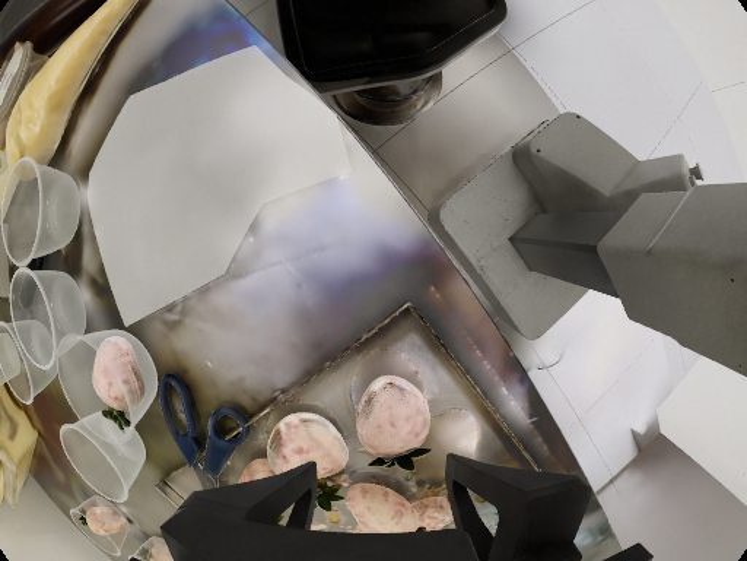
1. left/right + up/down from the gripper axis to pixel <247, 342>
Left 10.1 centimeters, then up 4.1 centimeters.
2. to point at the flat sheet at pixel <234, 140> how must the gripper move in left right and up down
Left 10.4 centimeters, then up 18.8 centimeters.
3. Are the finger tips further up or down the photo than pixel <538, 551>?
Up.
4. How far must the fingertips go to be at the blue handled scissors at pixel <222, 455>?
Around 17.4 centimeters.
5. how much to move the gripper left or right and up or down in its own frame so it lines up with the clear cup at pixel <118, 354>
Left 20.3 centimeters, then up 3.0 centimeters.
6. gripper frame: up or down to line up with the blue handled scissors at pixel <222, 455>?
Down.
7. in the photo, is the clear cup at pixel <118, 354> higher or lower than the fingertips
Higher.
